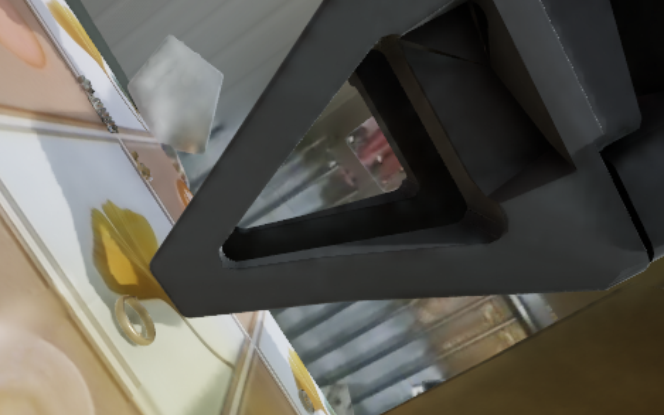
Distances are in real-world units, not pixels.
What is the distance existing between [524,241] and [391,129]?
52mm

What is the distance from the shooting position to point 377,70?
12.7 centimetres

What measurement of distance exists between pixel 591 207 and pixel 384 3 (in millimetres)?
42

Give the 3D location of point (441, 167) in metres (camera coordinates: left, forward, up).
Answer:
(-0.024, 0.133, 0.009)

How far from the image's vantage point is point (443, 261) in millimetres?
89

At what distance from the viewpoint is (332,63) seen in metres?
0.08

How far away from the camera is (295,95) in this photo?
84 millimetres

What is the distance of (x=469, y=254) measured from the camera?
88 mm

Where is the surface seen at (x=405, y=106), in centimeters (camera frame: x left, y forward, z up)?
(-1.5, 12.9, 2.3)

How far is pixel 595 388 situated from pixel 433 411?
4.3cm

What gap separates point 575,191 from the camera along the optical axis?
8.2 cm

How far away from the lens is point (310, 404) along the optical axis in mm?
232

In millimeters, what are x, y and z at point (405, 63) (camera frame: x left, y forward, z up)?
(-10, 86, 22)

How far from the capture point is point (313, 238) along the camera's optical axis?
0.13m

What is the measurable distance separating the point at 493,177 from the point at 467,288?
0.02 meters

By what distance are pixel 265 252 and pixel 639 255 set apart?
7.5 centimetres

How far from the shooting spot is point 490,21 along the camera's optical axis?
0.260 feet
